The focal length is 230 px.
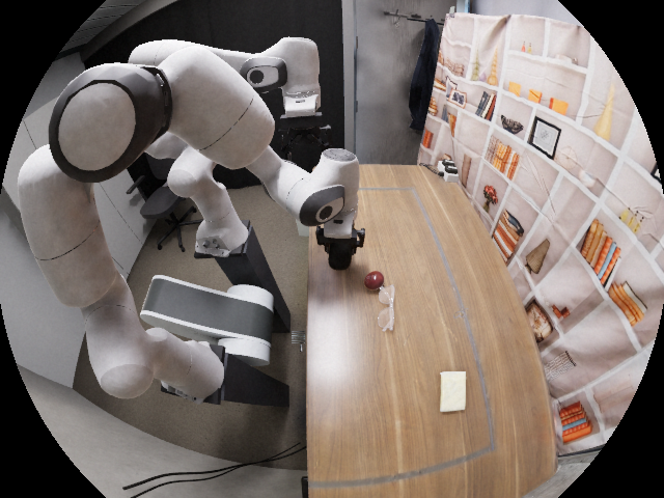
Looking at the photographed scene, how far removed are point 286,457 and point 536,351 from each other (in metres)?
1.352

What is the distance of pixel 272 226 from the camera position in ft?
6.906

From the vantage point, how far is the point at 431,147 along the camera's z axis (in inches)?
45.31

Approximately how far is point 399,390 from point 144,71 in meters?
0.710

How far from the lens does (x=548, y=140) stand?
0.416 metres

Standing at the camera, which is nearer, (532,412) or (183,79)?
(183,79)

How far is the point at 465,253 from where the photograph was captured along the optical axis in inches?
29.54

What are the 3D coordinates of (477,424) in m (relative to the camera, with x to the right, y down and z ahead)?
(0.381, 0.460, 0.395)

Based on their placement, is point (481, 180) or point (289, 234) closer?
point (481, 180)

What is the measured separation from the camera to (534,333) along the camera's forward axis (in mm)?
527

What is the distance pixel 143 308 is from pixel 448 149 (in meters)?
1.579

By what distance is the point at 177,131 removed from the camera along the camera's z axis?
194 mm

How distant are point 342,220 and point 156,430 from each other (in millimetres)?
1888

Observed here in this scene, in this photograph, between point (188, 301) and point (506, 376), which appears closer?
point (506, 376)

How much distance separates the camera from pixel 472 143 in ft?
2.588

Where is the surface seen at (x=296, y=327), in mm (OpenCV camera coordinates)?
(-242, 529, 1492)

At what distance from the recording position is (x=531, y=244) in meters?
0.566

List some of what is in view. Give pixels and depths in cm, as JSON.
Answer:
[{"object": "yellow sponge", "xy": [450, 386], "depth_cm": 46.7}, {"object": "clear glasses", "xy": [383, 294], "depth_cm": 65.4}]
